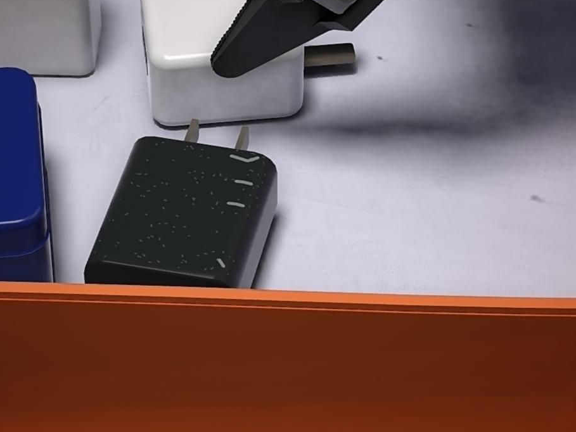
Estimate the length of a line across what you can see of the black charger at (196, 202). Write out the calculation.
Physical span ~ 3.9 cm
Edges: (111, 200), (276, 205)
Apparent span = sqrt((276 - 111)**2 + (205 - 200)**2) = 165 px
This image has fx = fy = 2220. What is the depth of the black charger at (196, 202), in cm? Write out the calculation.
Depth = focal length * physical span / apparent span = 2220 * 3.9 / 165 = 52.5 cm
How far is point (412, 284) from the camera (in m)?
0.51
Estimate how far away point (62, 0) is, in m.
0.54
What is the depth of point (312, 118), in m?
0.55
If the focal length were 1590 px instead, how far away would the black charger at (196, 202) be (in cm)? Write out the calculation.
Depth = focal length * physical span / apparent span = 1590 * 3.9 / 165 = 37.6 cm
